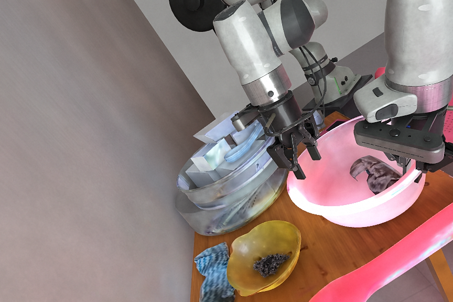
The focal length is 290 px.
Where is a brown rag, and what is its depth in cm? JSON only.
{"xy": [381, 169], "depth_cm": 68.9}
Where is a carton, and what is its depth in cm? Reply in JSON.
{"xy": [217, 155], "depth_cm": 83.4}
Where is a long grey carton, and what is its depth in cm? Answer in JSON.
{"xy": [218, 131], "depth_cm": 82.1}
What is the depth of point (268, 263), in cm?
65.7
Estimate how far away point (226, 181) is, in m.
0.75
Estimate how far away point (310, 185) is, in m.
0.78
